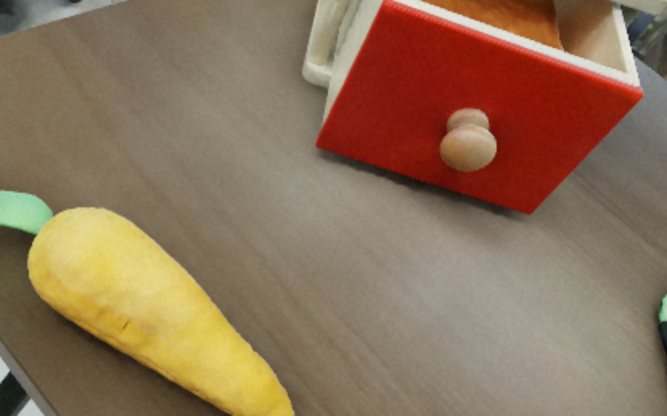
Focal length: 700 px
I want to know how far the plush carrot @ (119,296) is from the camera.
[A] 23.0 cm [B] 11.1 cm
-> A
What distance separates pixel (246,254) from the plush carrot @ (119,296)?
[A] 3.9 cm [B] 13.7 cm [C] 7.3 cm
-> C
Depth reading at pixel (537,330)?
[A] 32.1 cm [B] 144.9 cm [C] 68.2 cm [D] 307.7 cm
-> A
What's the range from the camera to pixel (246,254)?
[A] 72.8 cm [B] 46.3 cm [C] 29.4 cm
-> C
